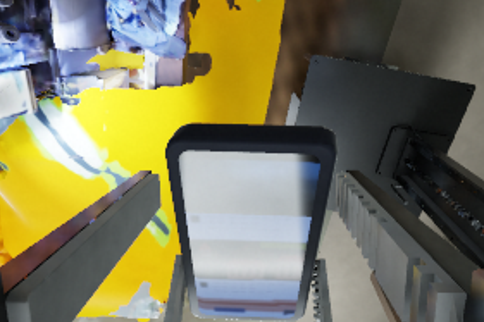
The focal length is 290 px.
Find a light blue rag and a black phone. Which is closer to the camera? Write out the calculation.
Light blue rag: pixel (130, 37), depth ≈ 45.1 cm
Black phone: pixel (224, 200), depth ≈ 15.0 cm
Depths: 15.0 < 45.1
Closer: black phone
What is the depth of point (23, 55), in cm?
32.2
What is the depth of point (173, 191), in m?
0.148
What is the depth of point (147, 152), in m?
0.442
